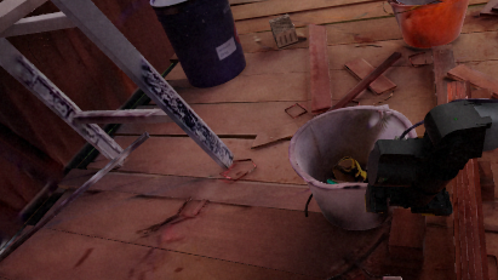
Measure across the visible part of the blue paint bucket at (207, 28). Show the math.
Physical size: about 27.4 cm
Opposite edges: (170, 42), (234, 20)
Size in the image = sqrt((234 - 170)^2 + (42 - 20)^2) = 68 px
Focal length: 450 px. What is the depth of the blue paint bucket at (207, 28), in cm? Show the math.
Distance = focal length * physical size / size in the image = 450 * 27.4 / 68 = 181.3 cm
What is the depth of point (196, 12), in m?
1.672
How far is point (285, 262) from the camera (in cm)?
108.1
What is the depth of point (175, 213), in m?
1.341
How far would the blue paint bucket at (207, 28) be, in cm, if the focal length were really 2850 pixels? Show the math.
Distance = focal length * physical size / size in the image = 2850 * 27.4 / 68 = 1148.4 cm
